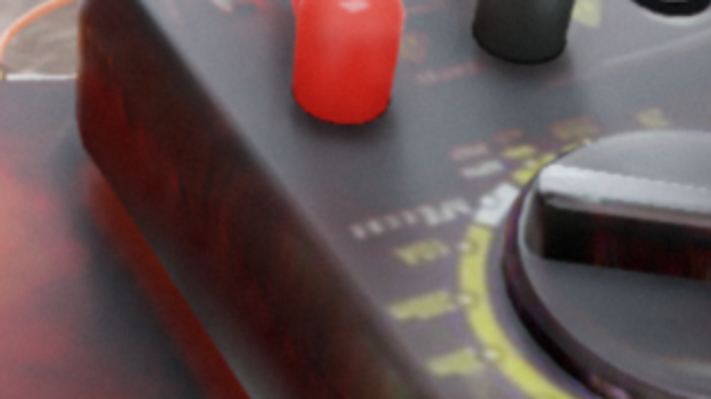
Prompt: If I drew a straight line from the spot at pixel (420, 115) to the red lead plug at (354, 42), how long would it be? Use cm. Tell me briefly.
Response: I'd say 1.3 cm.

Prompt: is the camera less than 40 cm away from the red lead plug at (354, 42)
True or false?
Response: True.

Prompt: So how far away from us is the spot at pixel (420, 115) in this picture? Use cm. Tell me briefly.
Response: Around 20.9 cm.

Prompt: the depth at the spot at pixel (471, 255)? Use cm. Tell me briefly.
Response: Its depth is about 19.5 cm.

